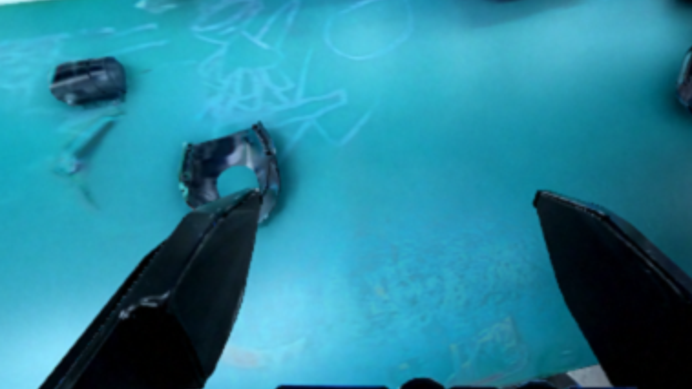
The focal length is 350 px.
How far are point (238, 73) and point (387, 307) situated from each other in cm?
17.5

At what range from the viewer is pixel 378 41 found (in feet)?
0.792

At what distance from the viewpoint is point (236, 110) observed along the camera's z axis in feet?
0.739

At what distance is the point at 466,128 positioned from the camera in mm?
217

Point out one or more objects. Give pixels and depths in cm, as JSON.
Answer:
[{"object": "black motor barrel", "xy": [97, 84], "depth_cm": 22.1}]

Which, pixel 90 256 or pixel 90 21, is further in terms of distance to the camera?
pixel 90 21

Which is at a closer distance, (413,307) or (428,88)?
(413,307)

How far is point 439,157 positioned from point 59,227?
22.0cm

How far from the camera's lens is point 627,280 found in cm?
6.5

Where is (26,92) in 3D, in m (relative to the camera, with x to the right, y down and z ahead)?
(-0.201, -0.064, 0.233)

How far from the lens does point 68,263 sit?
195 millimetres

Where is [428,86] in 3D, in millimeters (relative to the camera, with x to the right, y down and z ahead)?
(55, -71, 228)

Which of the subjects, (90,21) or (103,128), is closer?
(103,128)

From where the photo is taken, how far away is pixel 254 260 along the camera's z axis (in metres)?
0.193

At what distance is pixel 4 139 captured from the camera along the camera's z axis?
0.222 meters

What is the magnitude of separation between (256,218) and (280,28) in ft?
0.626

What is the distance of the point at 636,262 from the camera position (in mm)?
62

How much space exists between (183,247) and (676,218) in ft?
0.847
